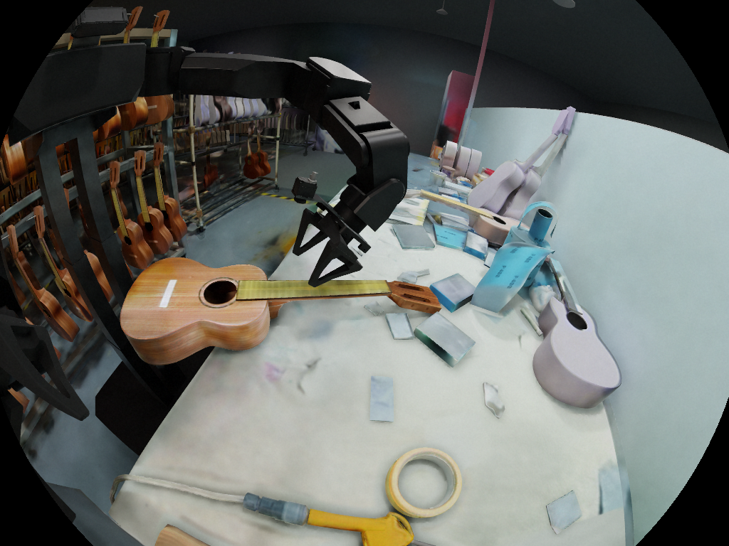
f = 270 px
The Euclidean distance from the yellow air blow gun @ (280,508) to the brown wooden ukulele @ (197,294) measures 336 mm.
The brown wooden ukulele @ (197,294) lies at roughly 374 mm from the camera.
Looking through the camera, the sandpaper sheet @ (553,506) is about 210 mm away.
The yellow air blow gun @ (280,508) appears at a camera distance of 196 mm.
As the crow flies, the pale purple ukulele @ (505,175) to the blue sandpaper roll @ (515,261) is 520 mm.
